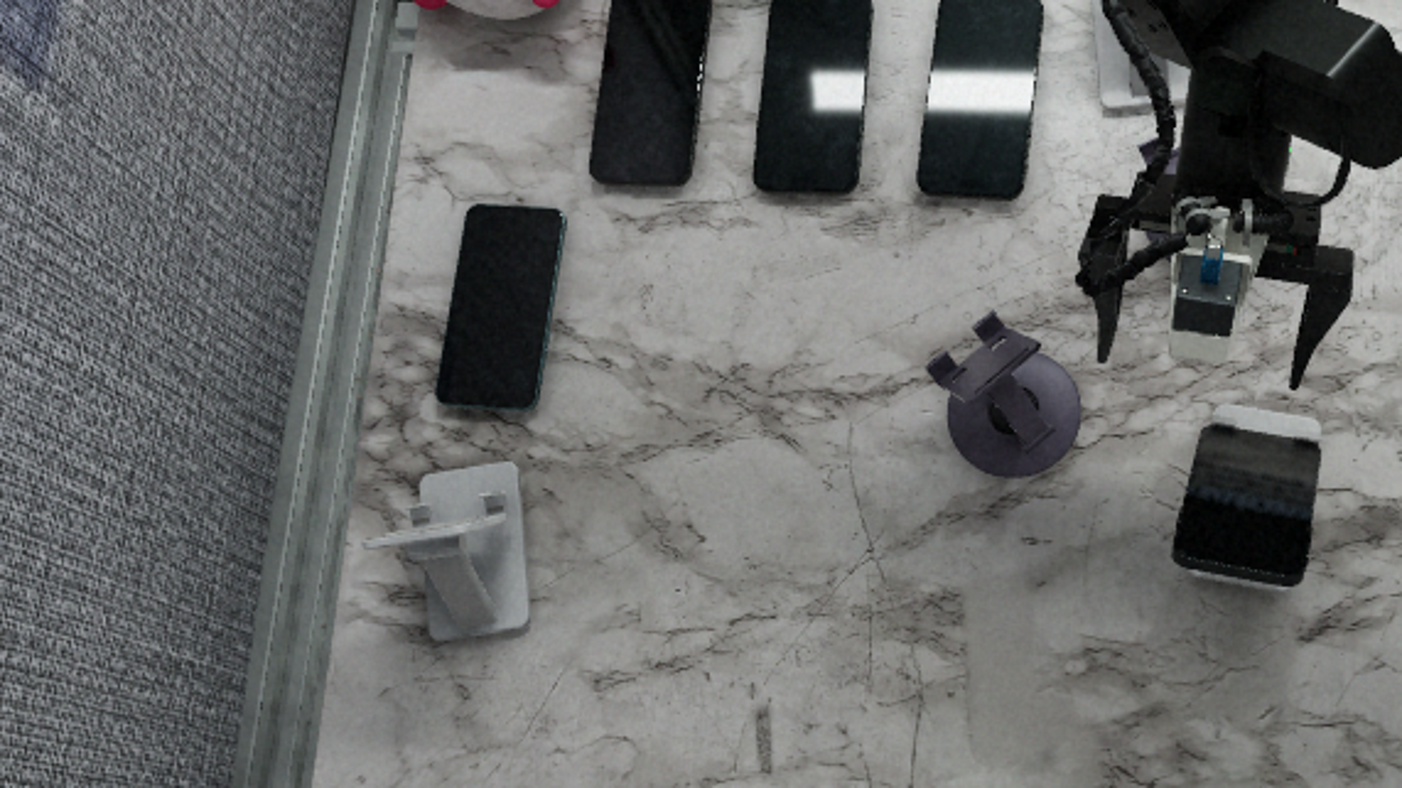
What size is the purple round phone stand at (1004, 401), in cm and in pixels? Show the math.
True size ≈ 8.9 cm
Endpoints: (967, 357), (1055, 461)
Apparent size = √((1055 − 967)² + (461 − 357)²) = 136 px
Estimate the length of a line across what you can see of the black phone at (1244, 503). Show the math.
True size ≈ 7.0 cm
Endpoints: (1186, 493), (1313, 516)
Apparent size = √((1313 − 1186)² + (516 − 493)²) = 129 px
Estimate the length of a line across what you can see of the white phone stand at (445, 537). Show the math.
True size ≈ 11.0 cm
Endpoints: (435, 474), (461, 637)
Apparent size = √((461 − 435)² + (637 − 474)²) = 165 px
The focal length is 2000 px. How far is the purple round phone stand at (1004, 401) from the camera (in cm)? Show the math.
Depth = focal length × true size / apparent size = 2000 × 8.9 / 136 = 130.9 cm
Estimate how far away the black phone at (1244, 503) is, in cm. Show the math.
Depth = focal length × true size / apparent size = 2000 × 7.0 / 129 = 108.5 cm
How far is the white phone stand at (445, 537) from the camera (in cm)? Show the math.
Depth = focal length × true size / apparent size = 2000 × 11.0 / 165 = 133.3 cm
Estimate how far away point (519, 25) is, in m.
1.394
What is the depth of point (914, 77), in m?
1.343
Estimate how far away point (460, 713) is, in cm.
127.2
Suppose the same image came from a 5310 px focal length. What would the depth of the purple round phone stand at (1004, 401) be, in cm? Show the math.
Depth = focal length × true size / apparent size = 5310 × 8.9 / 136 = 347.5 cm
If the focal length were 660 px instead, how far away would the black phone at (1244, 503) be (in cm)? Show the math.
Depth = focal length × true size / apparent size = 660 × 7.0 / 129 = 35.8 cm
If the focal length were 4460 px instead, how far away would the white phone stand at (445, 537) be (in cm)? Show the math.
Depth = focal length × true size / apparent size = 4460 × 11.0 / 165 = 297.3 cm
